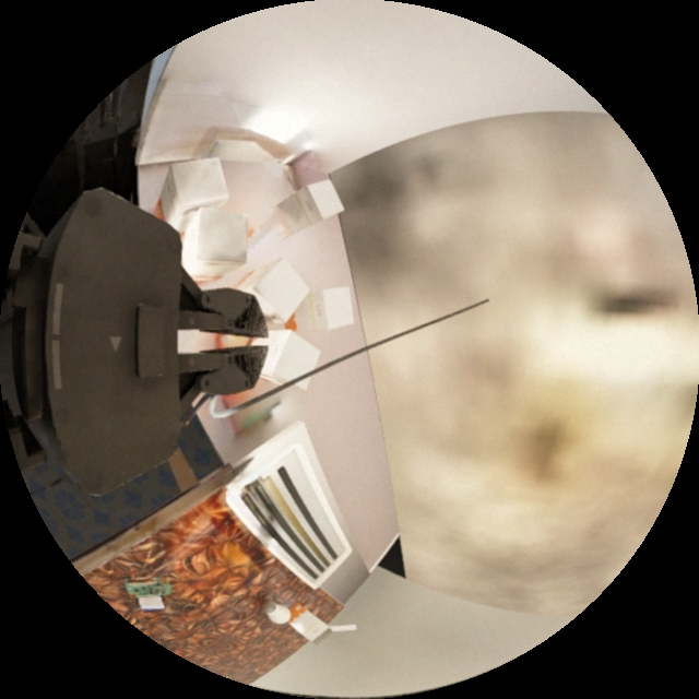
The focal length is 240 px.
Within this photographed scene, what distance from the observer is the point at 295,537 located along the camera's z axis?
0.29 metres

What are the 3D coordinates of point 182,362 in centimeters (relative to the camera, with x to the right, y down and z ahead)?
(-7.1, 0.5, 8.6)

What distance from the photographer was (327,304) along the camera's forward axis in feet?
0.91

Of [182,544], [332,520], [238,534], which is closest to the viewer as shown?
[182,544]

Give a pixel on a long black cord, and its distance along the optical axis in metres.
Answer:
[333, 363], 0.224 metres

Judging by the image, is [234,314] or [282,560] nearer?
[234,314]

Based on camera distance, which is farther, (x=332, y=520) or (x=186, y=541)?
(x=332, y=520)

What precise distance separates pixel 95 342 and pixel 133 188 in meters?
0.80

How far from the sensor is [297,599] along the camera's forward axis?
0.949 ft

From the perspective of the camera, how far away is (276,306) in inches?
8.85

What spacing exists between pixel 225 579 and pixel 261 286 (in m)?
0.39

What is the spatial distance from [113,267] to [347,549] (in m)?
0.58

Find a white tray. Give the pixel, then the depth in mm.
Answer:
[294, 455], 299 mm

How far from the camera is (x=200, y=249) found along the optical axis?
16.0 cm

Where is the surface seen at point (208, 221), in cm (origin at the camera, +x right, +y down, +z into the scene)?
(-12.0, -10.9, 16.1)

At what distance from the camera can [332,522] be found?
0.36 metres

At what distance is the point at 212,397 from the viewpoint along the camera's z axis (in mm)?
170

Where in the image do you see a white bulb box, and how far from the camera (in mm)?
[206,245], 164 mm

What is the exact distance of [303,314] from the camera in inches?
11.91

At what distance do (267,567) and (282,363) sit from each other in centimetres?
33.0
